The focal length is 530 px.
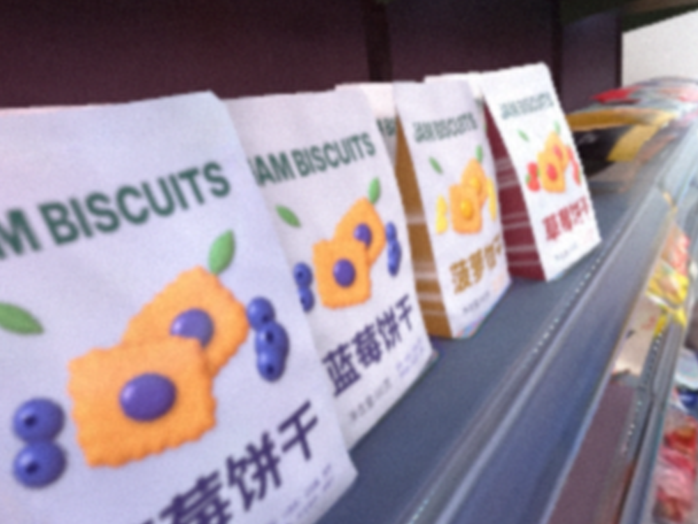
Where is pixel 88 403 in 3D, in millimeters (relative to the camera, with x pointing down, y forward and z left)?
(33, 126, 60)

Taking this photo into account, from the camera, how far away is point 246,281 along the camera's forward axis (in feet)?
0.527

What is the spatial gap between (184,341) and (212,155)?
0.057m

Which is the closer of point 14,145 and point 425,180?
point 14,145

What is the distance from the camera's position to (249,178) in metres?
0.169

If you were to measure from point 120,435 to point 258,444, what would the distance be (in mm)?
39

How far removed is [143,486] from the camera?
13.0 centimetres

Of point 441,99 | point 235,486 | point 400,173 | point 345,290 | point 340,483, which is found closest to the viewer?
point 235,486

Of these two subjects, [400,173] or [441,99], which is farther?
[441,99]

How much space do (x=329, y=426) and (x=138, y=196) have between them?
9.5 centimetres

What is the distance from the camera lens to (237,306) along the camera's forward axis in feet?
0.515

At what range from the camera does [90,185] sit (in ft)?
0.460

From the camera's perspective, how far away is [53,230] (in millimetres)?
132

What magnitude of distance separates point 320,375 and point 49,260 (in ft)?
0.287

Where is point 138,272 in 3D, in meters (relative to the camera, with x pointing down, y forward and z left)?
(0.003, 0.143, 0.055)

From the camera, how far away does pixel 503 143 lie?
328 mm

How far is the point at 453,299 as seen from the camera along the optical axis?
285 millimetres
